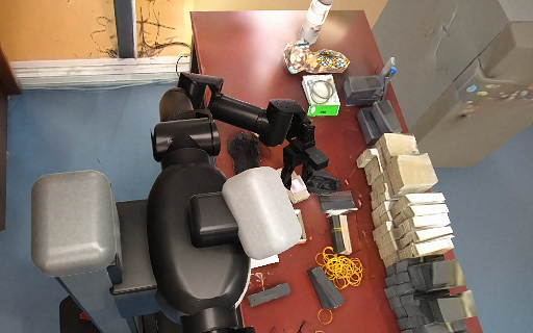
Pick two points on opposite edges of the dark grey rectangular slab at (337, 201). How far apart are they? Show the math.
True size ≈ 12.1 cm
Opposite edges: (319, 205), (352, 198)
Size in pixels = √((352 − 319)² + (205 − 198)²) = 34 px
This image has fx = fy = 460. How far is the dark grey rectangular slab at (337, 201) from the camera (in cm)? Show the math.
Depth = focal length × true size ÷ size in pixels = 460 × 12.1 ÷ 34 = 163.7 cm
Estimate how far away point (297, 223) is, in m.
0.823
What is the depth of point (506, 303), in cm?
242.9
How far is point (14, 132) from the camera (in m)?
2.286
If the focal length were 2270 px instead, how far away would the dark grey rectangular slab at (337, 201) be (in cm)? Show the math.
Depth = focal length × true size ÷ size in pixels = 2270 × 12.1 ÷ 34 = 807.9 cm
